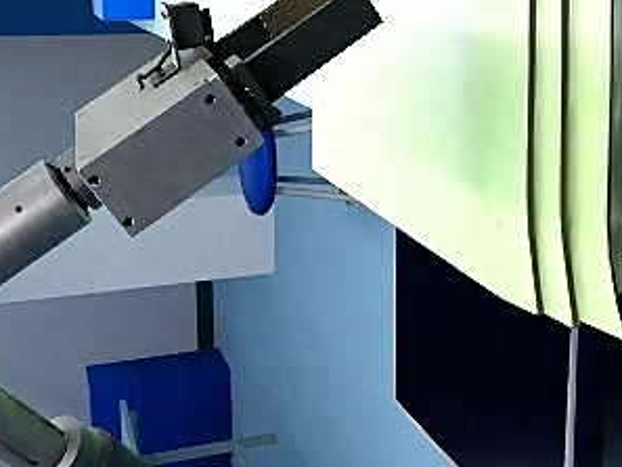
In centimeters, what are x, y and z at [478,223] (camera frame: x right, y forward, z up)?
(11.3, 60.7, 0.7)

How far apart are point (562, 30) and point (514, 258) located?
0.148 meters

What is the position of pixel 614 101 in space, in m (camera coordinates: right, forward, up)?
(0.162, 0.468, 0.070)

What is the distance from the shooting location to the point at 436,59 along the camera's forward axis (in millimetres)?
645

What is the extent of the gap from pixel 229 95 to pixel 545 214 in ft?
0.677

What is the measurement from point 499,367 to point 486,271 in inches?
28.75

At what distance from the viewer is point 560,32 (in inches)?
19.52

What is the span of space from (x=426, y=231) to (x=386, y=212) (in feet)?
0.276

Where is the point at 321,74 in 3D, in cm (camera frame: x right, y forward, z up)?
(1.1, 91.5, 16.2)

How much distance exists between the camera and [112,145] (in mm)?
447

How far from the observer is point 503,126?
559 millimetres

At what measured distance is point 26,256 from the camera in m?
0.510

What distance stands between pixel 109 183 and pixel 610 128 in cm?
26.1

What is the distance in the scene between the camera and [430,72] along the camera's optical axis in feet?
2.157

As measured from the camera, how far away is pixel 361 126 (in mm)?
814

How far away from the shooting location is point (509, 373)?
1305 mm

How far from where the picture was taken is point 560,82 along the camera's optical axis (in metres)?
0.502
